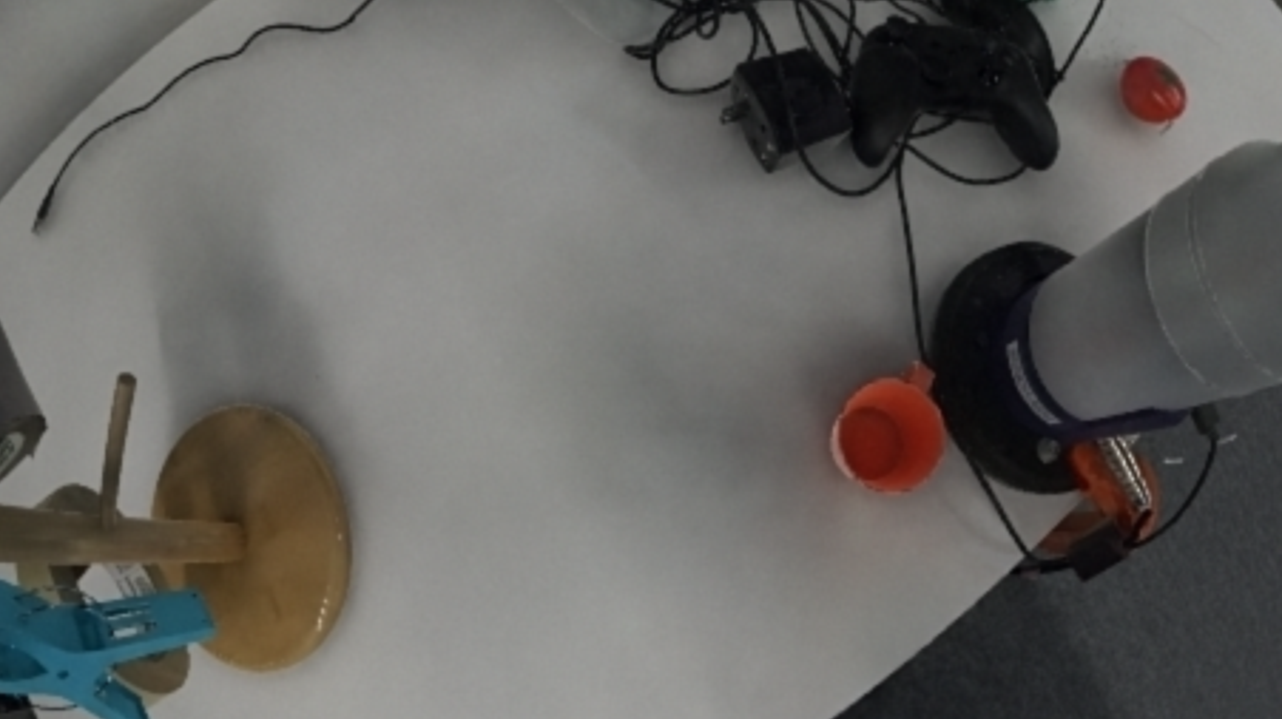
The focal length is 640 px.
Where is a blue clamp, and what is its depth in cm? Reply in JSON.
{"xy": [177, 618], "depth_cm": 15.6}
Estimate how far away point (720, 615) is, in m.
0.322
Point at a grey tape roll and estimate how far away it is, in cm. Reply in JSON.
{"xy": [12, 410], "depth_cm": 12.9}
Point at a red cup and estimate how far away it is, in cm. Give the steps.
Pixel: (885, 424)
Opposite edges: (869, 382), (915, 486)
Size in pixels = sqrt((915 - 869)^2 + (486 - 382)^2) = 114 px
Physical size ≈ 5.9 cm
Distance from the camera = focal length * physical size / size in pixels = 640 * 5.9 / 114 = 33.1 cm
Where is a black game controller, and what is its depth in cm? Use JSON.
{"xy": [950, 75], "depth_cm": 36.1}
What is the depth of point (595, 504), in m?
0.330
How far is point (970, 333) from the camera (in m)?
0.352
